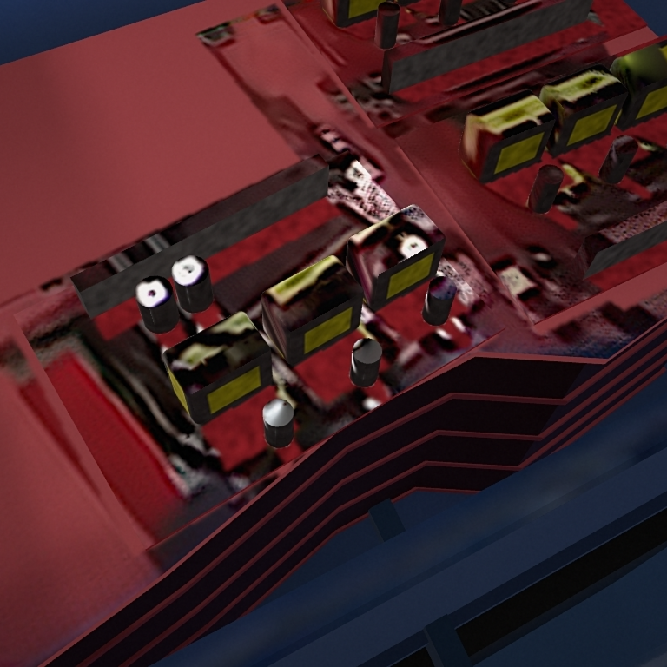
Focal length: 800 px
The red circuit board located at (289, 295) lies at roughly 32.9 centimeters from the camera.
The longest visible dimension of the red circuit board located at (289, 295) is 17.3 centimeters.
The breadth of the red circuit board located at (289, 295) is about 11.5 centimeters.
